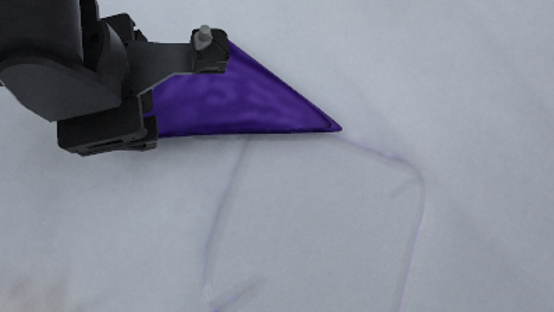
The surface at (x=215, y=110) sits 496 millimeters from the camera.
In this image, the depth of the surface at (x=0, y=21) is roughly 271 millimeters.
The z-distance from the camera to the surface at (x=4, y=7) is 275 millimeters.
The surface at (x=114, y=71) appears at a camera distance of 344 millimeters.
